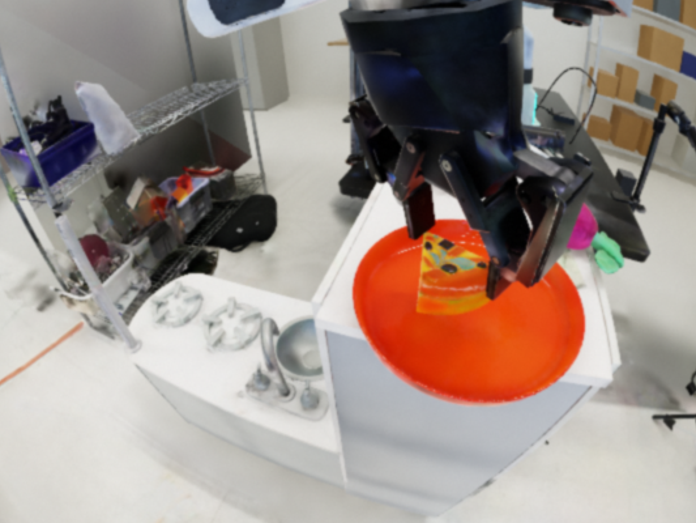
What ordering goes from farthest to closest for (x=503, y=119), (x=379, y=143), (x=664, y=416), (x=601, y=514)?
1. (x=664, y=416)
2. (x=601, y=514)
3. (x=379, y=143)
4. (x=503, y=119)

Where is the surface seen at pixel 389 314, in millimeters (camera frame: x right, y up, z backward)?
(31, -39, -259)

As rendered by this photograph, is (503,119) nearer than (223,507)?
Yes

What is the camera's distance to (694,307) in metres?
1.173

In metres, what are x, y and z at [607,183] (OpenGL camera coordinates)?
(0.598, 0.171, -0.639)

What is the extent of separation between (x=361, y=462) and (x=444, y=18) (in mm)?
601

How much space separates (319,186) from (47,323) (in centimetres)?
172.8

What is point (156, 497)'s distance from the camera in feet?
2.530

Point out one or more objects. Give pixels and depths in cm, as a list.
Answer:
- orange toy pizza slice (457,275): 21.2 cm

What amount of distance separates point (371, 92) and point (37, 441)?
1555 mm

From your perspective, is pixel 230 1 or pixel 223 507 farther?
pixel 223 507

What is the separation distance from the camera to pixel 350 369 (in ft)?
1.074

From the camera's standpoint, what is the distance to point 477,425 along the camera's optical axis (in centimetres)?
32.6

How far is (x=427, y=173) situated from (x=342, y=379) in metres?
0.240

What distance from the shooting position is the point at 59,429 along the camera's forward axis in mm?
883

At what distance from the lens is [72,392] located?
1010mm

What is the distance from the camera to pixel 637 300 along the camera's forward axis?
1.264 m

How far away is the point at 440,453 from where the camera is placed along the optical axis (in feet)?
1.317
